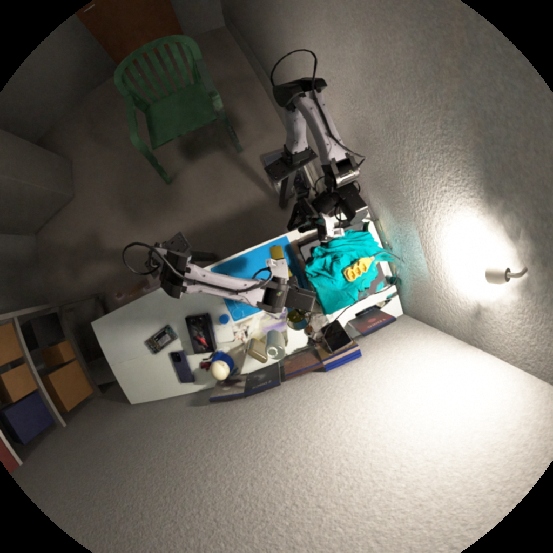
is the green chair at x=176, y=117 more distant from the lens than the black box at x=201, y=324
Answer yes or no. yes
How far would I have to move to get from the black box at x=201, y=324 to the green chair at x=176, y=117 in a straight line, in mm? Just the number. 1280
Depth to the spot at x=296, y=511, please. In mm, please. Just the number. 251
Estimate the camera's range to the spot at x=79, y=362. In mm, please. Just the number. 1091
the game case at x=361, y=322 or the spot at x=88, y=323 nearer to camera game case at x=361, y=322
